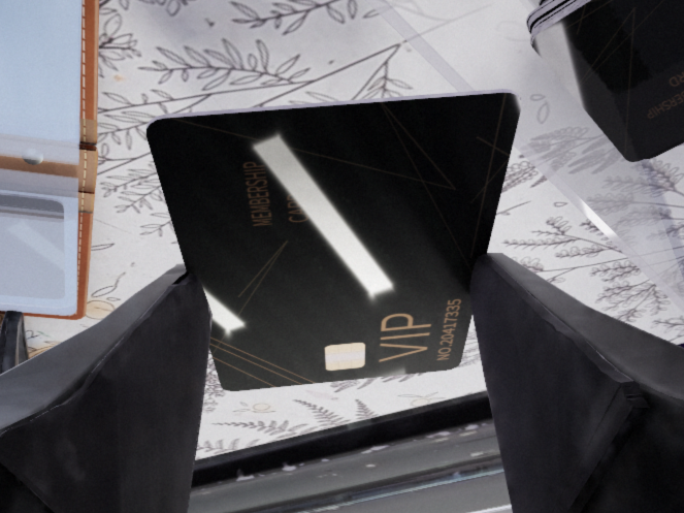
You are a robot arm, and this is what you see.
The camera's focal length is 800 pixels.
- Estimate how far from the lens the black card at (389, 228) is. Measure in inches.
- Around 5.3in.
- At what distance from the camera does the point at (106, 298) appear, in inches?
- Around 11.2in.
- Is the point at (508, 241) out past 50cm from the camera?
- No.
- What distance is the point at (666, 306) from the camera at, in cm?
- Around 31.4cm.
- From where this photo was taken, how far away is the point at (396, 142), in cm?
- Around 11.9cm.
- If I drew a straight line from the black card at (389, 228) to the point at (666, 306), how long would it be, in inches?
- Around 8.5in.
